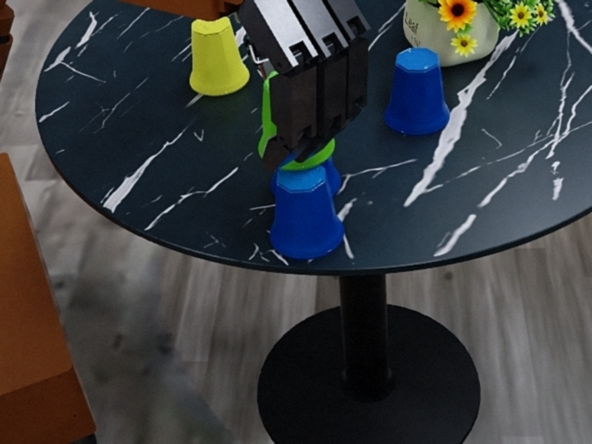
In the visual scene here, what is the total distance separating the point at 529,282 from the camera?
5.951 ft

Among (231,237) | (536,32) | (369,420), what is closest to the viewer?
(231,237)

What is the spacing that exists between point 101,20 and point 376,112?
0.449 m

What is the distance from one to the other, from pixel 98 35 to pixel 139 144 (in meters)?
0.269

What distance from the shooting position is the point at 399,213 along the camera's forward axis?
3.075 feet

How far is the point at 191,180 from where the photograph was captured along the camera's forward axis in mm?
1004

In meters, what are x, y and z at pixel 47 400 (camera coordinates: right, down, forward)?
(-0.362, 0.259, 1.343)

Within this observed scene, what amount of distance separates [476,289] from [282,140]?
1.142 metres

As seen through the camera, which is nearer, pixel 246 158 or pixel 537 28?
pixel 246 158

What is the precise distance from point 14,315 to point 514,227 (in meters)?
0.833

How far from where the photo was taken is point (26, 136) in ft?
7.626

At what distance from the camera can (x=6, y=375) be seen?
132.7 cm

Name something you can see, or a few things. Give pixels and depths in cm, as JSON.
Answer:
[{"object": "blue plastic cup", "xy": [425, 105], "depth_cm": 101.1}, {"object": "yellow plastic cup", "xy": [219, 67], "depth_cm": 110.6}]

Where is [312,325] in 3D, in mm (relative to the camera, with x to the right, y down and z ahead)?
(31, 197, 1763)

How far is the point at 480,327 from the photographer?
1.739 metres

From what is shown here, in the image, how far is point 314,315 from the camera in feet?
5.846

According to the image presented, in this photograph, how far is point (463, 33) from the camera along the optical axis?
1033mm

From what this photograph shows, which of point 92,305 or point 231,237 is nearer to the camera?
point 231,237
